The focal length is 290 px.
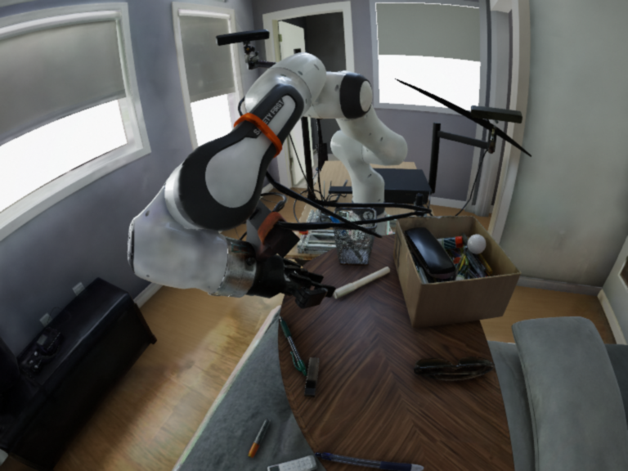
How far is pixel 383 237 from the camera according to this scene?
0.767 metres

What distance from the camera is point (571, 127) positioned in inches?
45.25

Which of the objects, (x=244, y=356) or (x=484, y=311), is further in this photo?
(x=244, y=356)

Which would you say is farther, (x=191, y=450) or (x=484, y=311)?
(x=191, y=450)

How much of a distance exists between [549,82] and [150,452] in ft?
9.459

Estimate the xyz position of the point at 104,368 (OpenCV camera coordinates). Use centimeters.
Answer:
(-116.3, 73.7, 119.7)

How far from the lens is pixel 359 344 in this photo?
0.471 meters

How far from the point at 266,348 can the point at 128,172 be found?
5.029 ft

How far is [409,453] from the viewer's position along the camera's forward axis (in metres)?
0.294

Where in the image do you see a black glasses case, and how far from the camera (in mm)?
(425,244), 562 mm

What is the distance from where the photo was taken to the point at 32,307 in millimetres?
1072

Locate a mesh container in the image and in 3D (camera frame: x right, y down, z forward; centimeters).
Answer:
(342, 259), at (6.7, 5.8, 68.8)

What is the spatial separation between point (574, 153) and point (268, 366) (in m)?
2.015

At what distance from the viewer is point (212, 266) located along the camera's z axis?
36.3cm

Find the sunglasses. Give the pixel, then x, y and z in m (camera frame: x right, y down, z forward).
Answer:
(426, 365), at (0.170, 0.197, 0.386)

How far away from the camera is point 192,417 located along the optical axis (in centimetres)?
119.5

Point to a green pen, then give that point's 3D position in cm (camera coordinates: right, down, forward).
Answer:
(302,364), at (-1.9, 20.5, 43.2)

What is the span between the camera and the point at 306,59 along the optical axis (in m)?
0.469

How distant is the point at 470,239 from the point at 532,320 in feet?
1.433

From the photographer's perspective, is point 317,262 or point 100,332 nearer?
point 317,262

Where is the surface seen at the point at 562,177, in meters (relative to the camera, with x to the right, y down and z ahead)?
(1.548, -0.360, 1.320)
